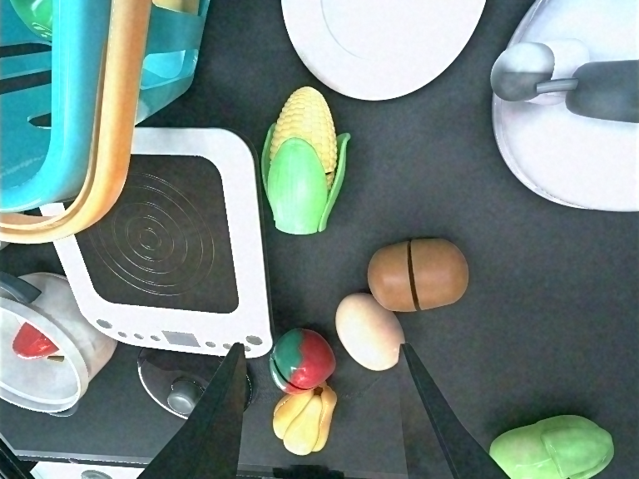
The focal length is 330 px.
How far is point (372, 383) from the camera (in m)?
0.292
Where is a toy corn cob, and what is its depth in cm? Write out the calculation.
Pixel: (299, 193)
Endpoints: (267, 185), (327, 185)
Size in pixels = 327 - 267 = 60 px
Actual size ≈ 3.3 cm
Distance = focal length * actual size / size in pixels = 330 * 3.3 / 60 = 18.1 cm
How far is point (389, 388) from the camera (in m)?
0.292
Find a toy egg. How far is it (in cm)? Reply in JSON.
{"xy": [378, 345], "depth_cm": 21.8}
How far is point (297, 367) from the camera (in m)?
0.236
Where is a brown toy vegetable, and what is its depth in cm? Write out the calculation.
Pixel: (389, 263)
Endpoints: (387, 246), (395, 311)
Size in pixels = sqrt((395 - 387)^2 + (311 - 246)^2) = 65 px
Actual size ≈ 4.0 cm
Distance = focal length * actual size / size in pixels = 330 * 4.0 / 65 = 20.3 cm
